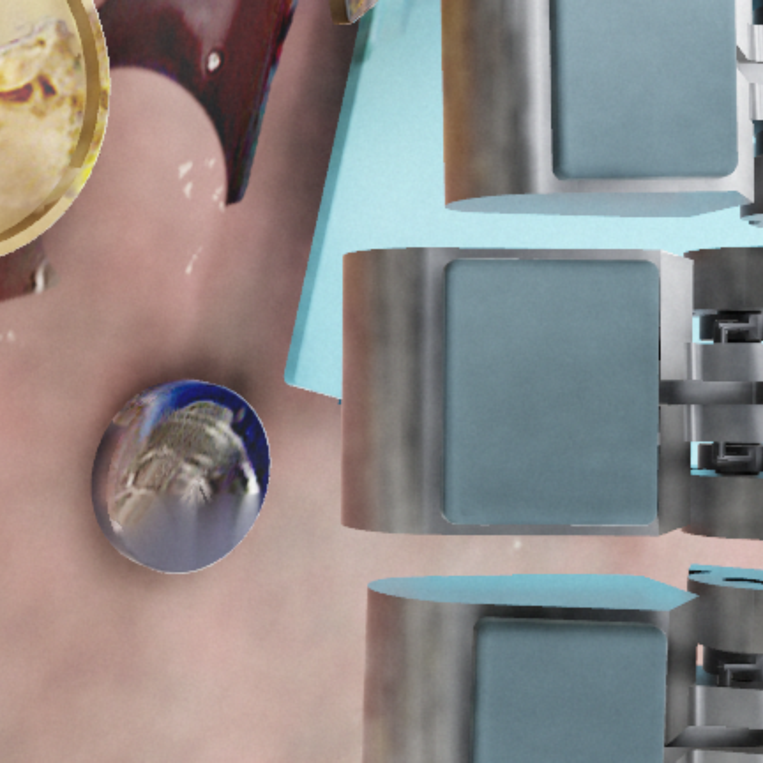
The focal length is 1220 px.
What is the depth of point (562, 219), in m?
0.211
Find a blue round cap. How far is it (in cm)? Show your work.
Location: (175, 495)
Edges: (149, 568), (211, 383)
Size in the image = sqrt((211 - 149)^2 + (568 - 383)^2) = 195 px
Physical size: about 3.2 cm
Distance = focal length * physical size / size in the image = 1220 * 3.2 / 195 = 20.0 cm
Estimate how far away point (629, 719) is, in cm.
9.6
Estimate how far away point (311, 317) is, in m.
0.188
